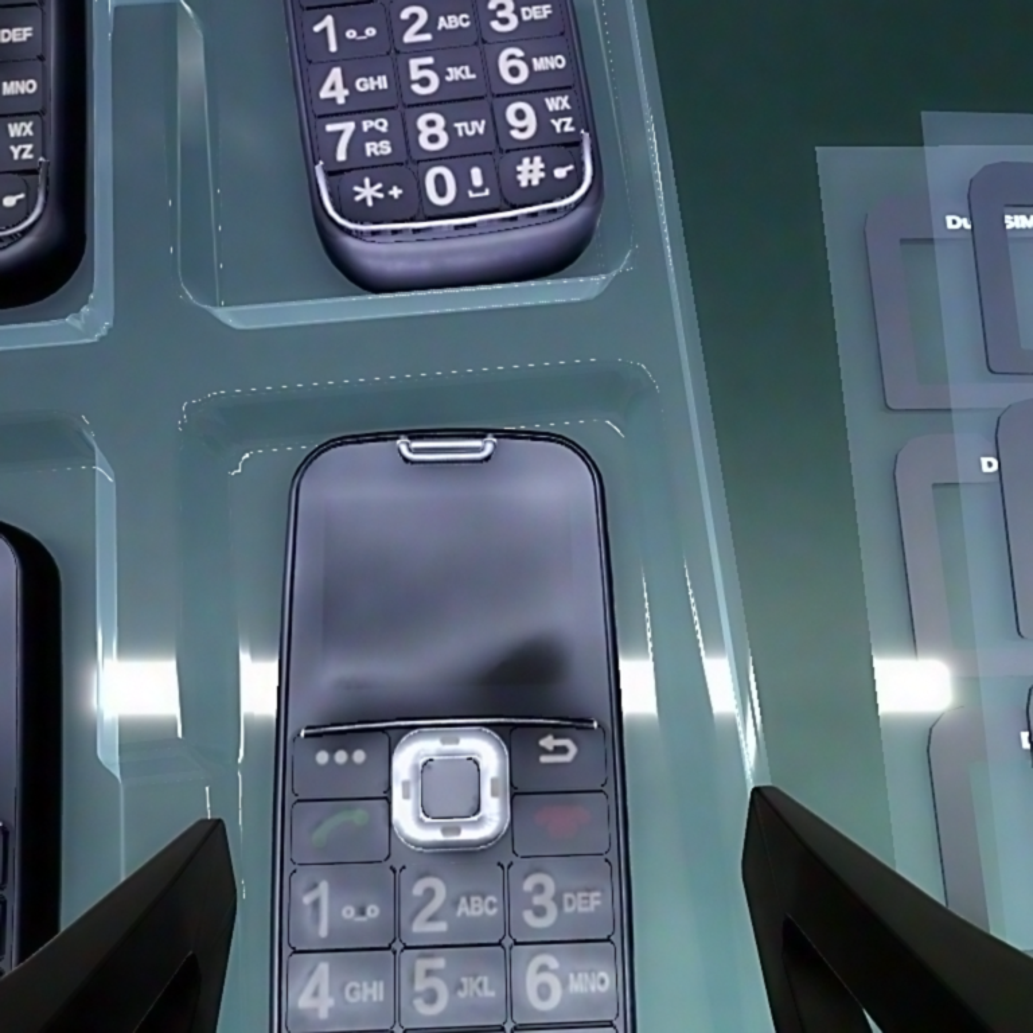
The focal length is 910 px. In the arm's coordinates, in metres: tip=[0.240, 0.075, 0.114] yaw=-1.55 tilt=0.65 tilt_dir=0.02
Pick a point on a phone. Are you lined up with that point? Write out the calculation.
Phone: at (515, 876)
Where the gripper would land if lowered vertically: (488, 822)
Gap right in the picture ≈ 0.004 m
Gap up in the picture ≈ -0.007 m
Picture right, in the arm's axes = (cos(yaw), sin(yaw)) = (cos(-1.55), sin(-1.55)) = (0.021, -1.000)
Picture up, in the arm's axes = (-sin(yaw), cos(yaw)) = (1.000, 0.021)
Move = gap right · picture right + gap up · picture up = 0.004 · (0.021, -1.000) + (-0.007) · (1.000, 0.021) = (-0.007, -0.004) m
Target = tip + move = (0.240, 0.075) + (-0.007, -0.004) = (0.233, 0.071) m
Distance to move = √((-0.007)² + (-0.004)²) = 0.008 m
Lined up (within 0.02 m)? 0.008 < 0.02, so yes
